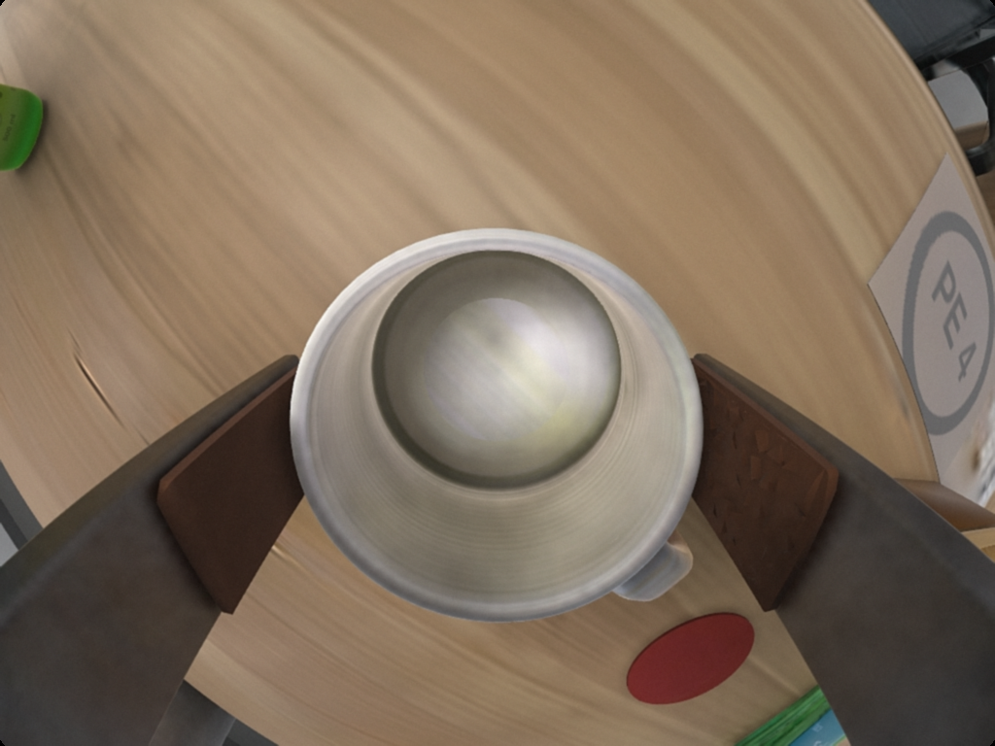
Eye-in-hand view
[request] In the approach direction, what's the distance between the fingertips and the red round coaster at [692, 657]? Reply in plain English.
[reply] Along the gripper's pointing direction, the red round coaster at [692, 657] lies ahead of the fingertips by 58 millimetres.
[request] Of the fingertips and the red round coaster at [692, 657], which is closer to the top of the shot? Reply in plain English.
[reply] The fingertips are closer to the top edge than the red round coaster at [692, 657].
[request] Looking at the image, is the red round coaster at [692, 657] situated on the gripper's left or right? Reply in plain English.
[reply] The red round coaster at [692, 657] is positioned to the gripper's right.
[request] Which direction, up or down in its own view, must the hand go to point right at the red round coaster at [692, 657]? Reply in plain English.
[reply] As shown by the wrist cam, the gripper reaches the red round coaster at [692, 657] in aim by moving down.
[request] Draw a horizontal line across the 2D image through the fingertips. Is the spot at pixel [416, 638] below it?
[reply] Yes.
